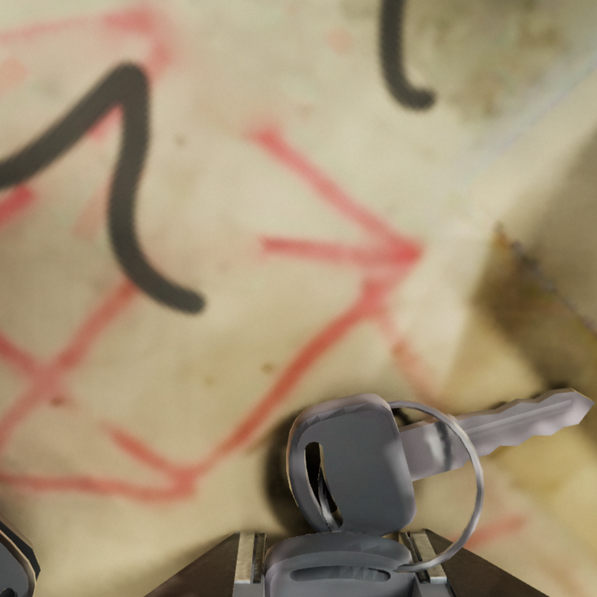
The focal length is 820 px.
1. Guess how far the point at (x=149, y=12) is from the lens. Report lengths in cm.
~12.1 centimetres.
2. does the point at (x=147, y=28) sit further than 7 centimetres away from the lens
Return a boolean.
True
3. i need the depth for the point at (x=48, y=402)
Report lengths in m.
~0.144 metres.
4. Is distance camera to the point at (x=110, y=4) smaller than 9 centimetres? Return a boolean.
False
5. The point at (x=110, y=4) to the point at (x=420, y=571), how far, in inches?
~4.0 inches.
